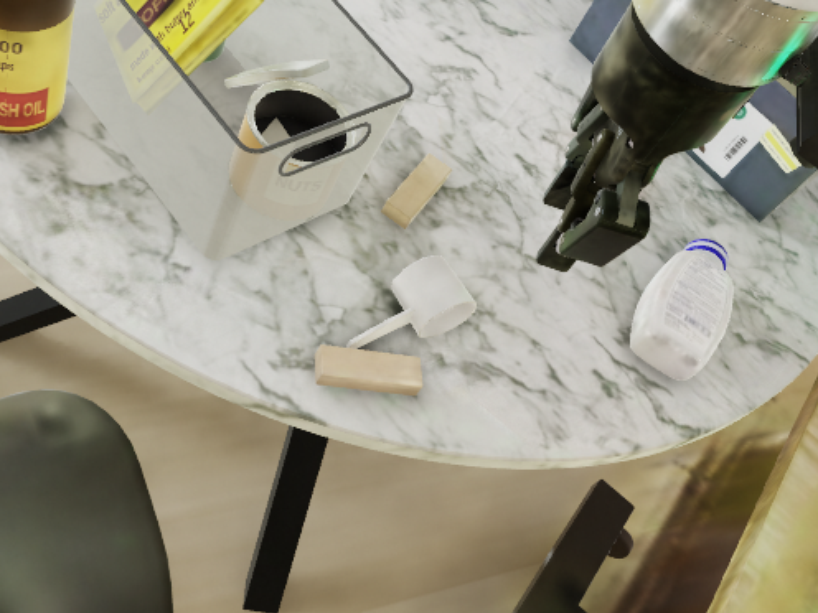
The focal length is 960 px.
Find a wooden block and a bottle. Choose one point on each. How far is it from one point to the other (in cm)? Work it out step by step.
Wooden block: pixel (396, 376), depth ≈ 67.5 cm
Bottle: pixel (691, 280), depth ≈ 79.1 cm
Gap across the image ≈ 25.9 cm
Depth gap = 79.1 − 67.5 = 11.6 cm
Straight-line distance = √(gap across the image² + depth gap²) = √(25.9² + 11.6²) = 28.4 cm
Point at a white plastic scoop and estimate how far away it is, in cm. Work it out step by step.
Position in the image: (431, 299)
Edges: (365, 344), (458, 277)
Apparent size = √((458 − 365)² + (344 − 277)²) = 115 px
Physical size ≈ 8.4 cm
Depth = focal length × physical size ÷ apparent size = 960 × 8.4 ÷ 115 = 70.1 cm
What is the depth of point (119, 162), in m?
0.714
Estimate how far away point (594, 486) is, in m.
1.518
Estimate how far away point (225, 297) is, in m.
0.681
